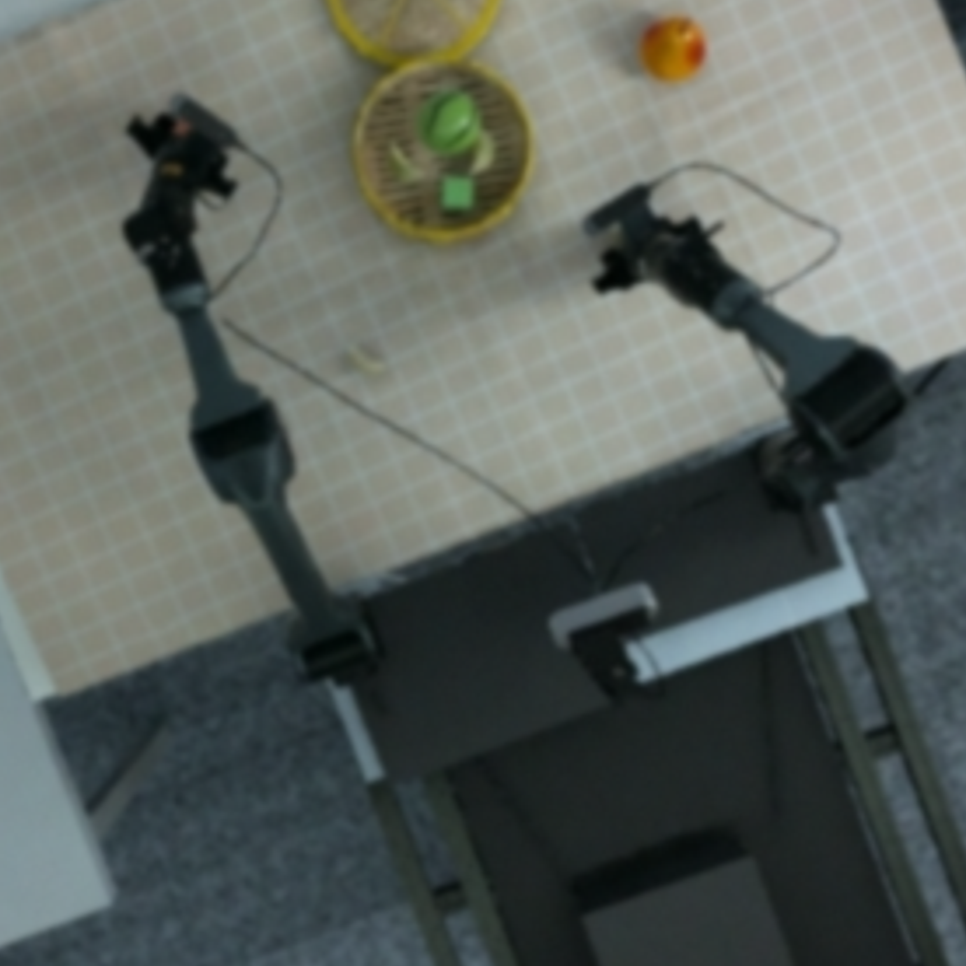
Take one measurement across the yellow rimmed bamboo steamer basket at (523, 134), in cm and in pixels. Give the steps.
Physical size ≈ 23.3 cm
Edges: (442, 56), (442, 244)
Size in the image = 244 − 56 = 188 px
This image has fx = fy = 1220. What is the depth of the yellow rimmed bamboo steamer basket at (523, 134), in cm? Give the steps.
Depth = focal length × physical size ÷ size in the image = 1220 × 23.3 ÷ 188 = 151.2 cm
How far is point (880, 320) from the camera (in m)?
1.538
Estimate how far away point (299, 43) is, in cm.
154.5
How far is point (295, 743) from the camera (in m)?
2.335
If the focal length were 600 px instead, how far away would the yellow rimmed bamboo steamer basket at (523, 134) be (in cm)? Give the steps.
Depth = focal length × physical size ÷ size in the image = 600 × 23.3 ÷ 188 = 74.4 cm
